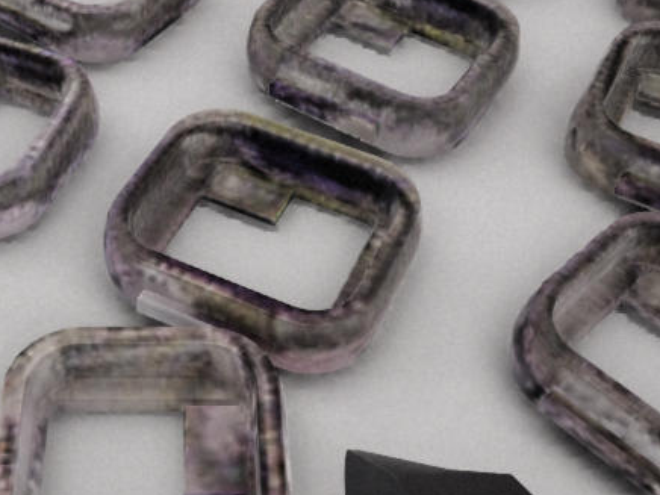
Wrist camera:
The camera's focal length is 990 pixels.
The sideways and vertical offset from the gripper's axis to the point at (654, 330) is 8 cm to the right and 1 cm up.
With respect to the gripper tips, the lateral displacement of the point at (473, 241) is 6 cm to the right.
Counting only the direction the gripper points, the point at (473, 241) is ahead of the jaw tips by 5 cm.
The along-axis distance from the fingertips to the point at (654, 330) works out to 3 cm.
